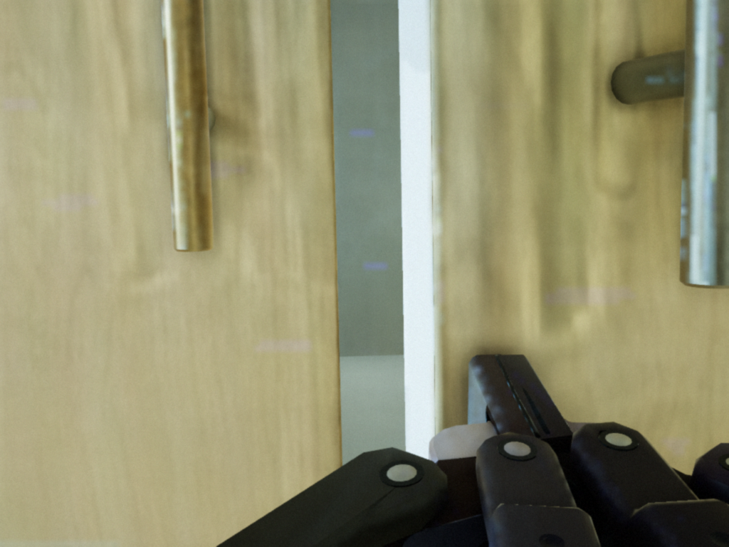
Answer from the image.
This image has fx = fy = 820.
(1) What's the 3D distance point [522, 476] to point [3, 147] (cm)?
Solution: 21.8 centimeters
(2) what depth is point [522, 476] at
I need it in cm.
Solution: 11.4 centimeters
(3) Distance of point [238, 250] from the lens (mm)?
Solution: 274 millimeters
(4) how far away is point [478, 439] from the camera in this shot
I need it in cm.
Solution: 13.4 centimeters
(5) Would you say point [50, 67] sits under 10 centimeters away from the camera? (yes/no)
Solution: no
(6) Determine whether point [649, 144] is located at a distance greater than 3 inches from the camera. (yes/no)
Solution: yes
